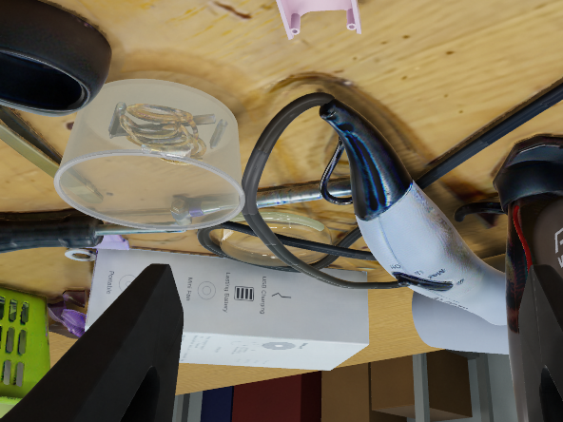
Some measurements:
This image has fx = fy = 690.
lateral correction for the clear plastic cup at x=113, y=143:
Left.
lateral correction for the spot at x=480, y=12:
Right.
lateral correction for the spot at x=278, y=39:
Left.
